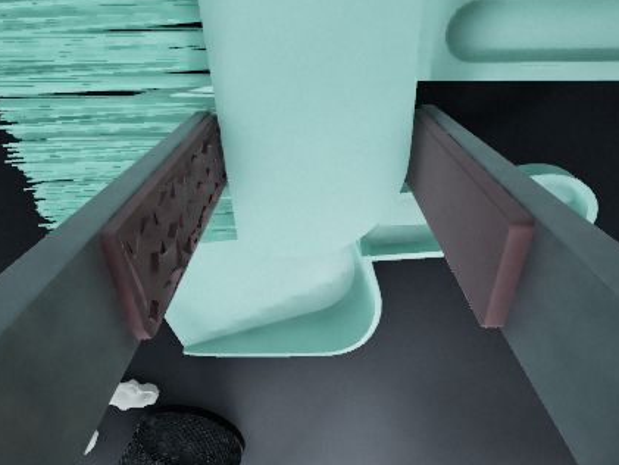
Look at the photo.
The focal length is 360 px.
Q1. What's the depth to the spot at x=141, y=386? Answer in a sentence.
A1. I'd estimate 26.2 centimetres.

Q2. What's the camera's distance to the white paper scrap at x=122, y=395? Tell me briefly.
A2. Depth: 26.2 centimetres.

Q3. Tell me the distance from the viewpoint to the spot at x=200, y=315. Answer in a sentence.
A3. I'd estimate 22.0 centimetres.

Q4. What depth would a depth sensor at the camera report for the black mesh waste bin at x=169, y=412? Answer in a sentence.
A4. It's 27.2 centimetres away.

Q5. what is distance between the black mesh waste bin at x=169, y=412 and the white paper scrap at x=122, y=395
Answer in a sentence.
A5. I get 3.5 centimetres.

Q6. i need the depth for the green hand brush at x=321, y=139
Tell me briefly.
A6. 8.5 centimetres.

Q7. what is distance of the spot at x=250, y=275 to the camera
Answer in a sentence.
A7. It's 19.9 centimetres away.

